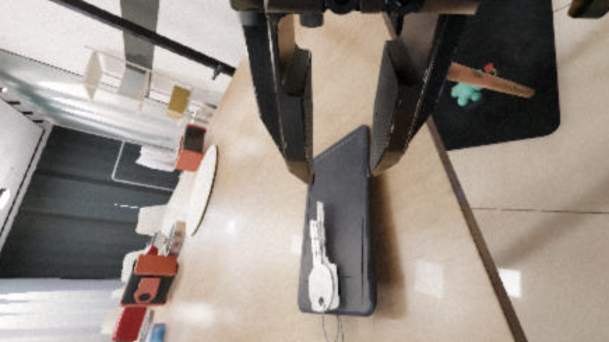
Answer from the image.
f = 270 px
**What's the camera depth reading for the round speckled mat at (197, 222)? (Unit: m) Round it.**
0.54 m

**Pixel (497, 226) to pixel (482, 306), how far? (Unit: m) Round it.**
0.83 m

**Given 1 m, is pixel (497, 226) nearer the camera than that? (Y/N)**
Y

**Give the 3D distance separating pixel (464, 157) and the round speckled mat at (197, 222). (Unit: m) Round it.**
0.84 m

**Looking at this photo, is pixel (242, 182) or pixel (523, 91) farther from where the picture was taken?**
pixel (523, 91)

**Give me the range from the camera to pixel (347, 289). (Unit: m) Round it.**
0.14 m

